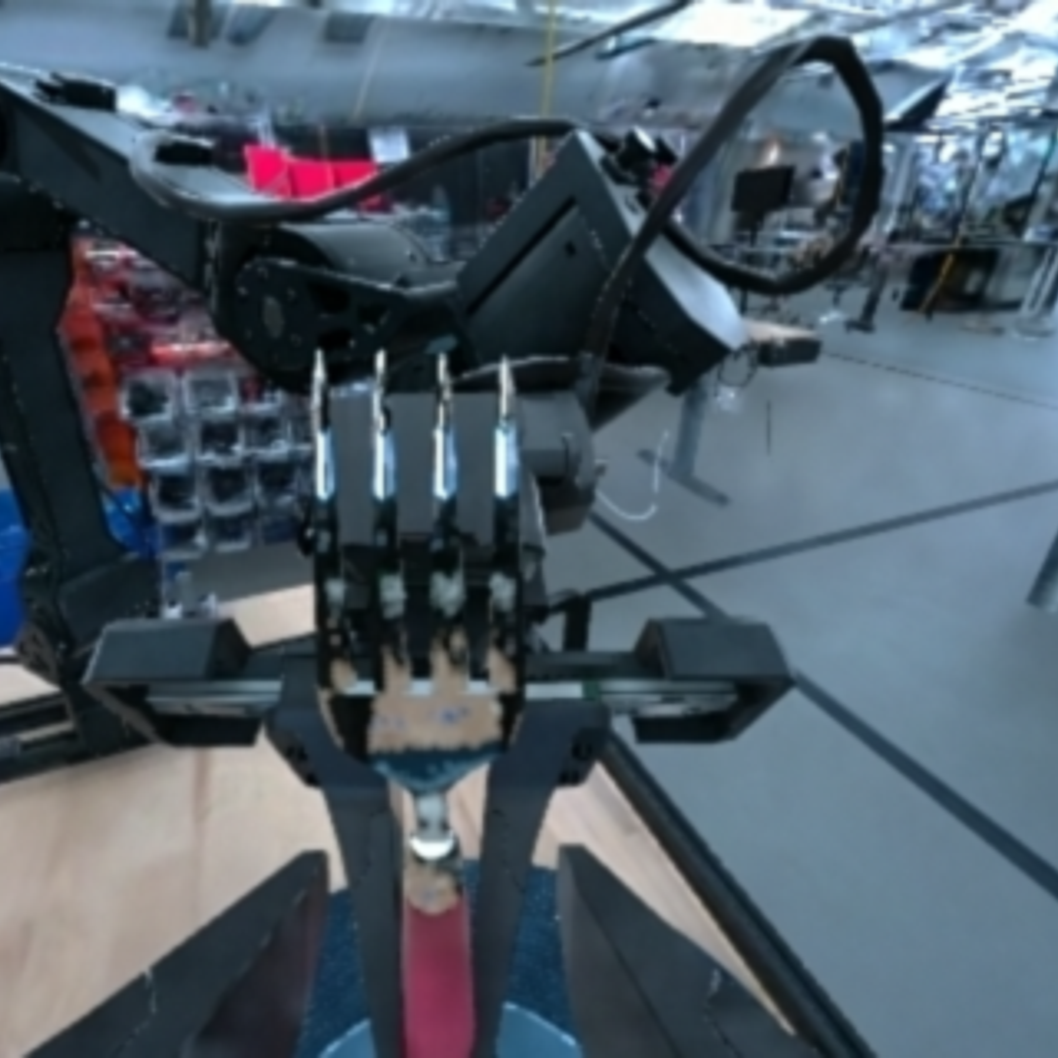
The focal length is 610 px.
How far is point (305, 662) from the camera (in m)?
0.158
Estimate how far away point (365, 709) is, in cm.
7.5
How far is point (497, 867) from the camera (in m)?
0.138
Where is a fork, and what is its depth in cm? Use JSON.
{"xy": [378, 722], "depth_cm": 7.6}
